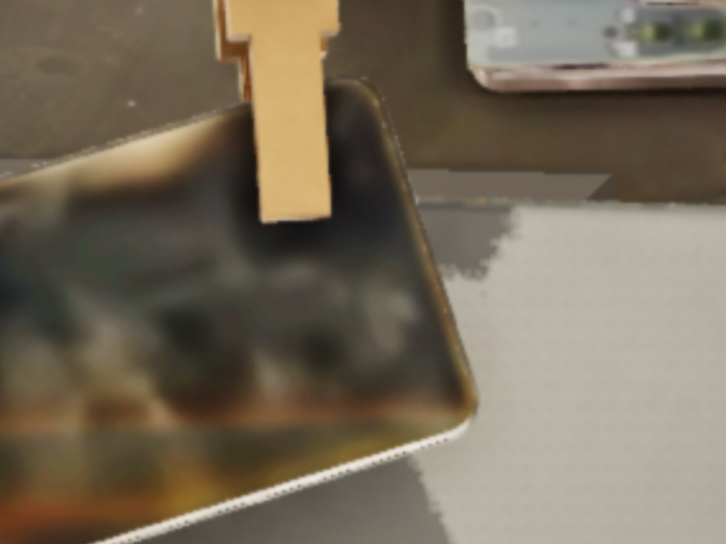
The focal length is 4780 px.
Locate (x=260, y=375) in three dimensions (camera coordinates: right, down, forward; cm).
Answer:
(-2.0, 2.0, 92.1)

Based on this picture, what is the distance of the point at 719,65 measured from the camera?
1.29m

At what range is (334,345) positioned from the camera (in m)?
0.92

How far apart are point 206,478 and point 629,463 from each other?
9.9 centimetres

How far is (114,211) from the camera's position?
3.026 feet

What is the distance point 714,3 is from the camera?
1.29 metres

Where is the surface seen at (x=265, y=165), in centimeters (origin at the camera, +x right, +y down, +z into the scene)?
(-1.9, -2.0, 92.0)

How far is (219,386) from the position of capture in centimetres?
92.0

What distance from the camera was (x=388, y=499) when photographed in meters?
0.96

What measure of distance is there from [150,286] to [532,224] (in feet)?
0.34

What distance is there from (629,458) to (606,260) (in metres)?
0.04

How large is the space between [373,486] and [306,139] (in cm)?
8.2

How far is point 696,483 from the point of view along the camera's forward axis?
96.7 cm

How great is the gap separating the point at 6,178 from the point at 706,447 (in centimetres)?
15.6

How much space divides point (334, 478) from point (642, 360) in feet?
0.23

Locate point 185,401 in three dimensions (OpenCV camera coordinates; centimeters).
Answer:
(-3.4, 2.5, 91.8)

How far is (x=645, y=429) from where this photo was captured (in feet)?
3.19

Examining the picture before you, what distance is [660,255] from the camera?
3.248ft
